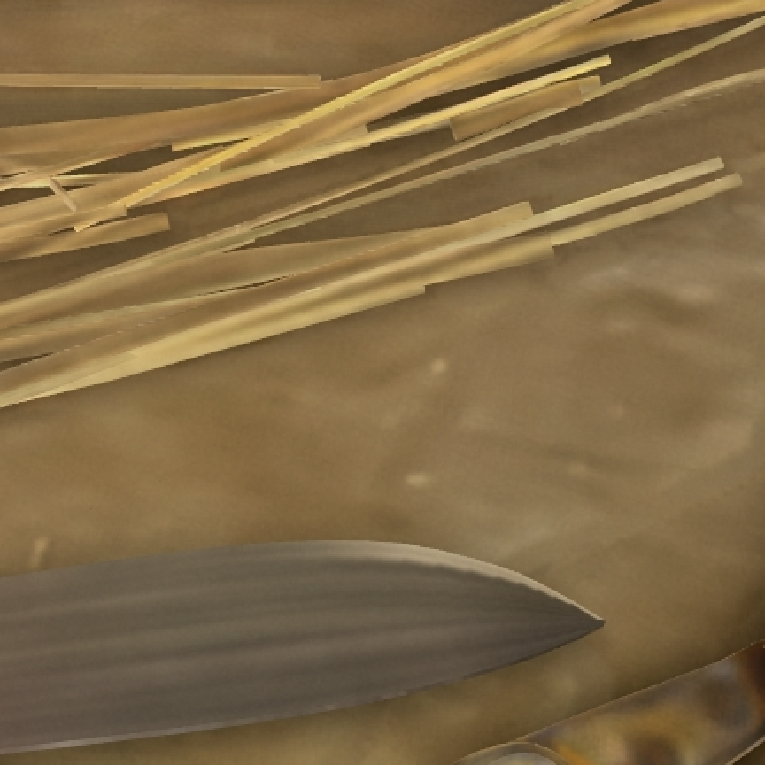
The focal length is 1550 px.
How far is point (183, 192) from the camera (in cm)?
26.4
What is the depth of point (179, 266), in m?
0.254
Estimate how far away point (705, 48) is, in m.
0.270
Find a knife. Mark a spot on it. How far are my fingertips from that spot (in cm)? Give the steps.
Where the fingertips would meet: at (381, 219), depth ≈ 14.0 cm
Knife: at (282, 617), depth ≈ 22.3 cm
Forward = object depth - fingertip depth = 22.3 - 14.0 = 8.3 cm
Right of the fingertips ≈ -0.9 cm
Down from the fingertips ≈ 5.5 cm
Total distance = sqrt(forward^2 + right^2 + down^2) = sqrt(8.3^2 + (-0.9)^2 + 5.5^2) = 10.0 cm
